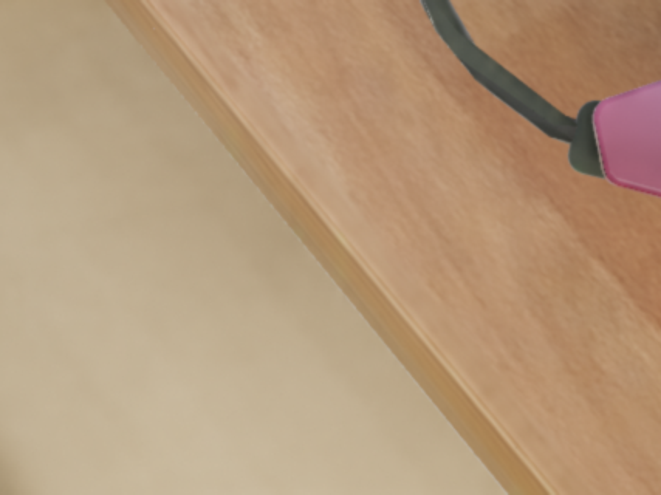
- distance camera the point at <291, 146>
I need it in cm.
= 45.1
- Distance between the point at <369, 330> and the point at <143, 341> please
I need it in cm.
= 7.9
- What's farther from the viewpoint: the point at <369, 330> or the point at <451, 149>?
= point at <369, 330>
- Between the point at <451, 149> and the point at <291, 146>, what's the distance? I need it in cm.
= 4.0
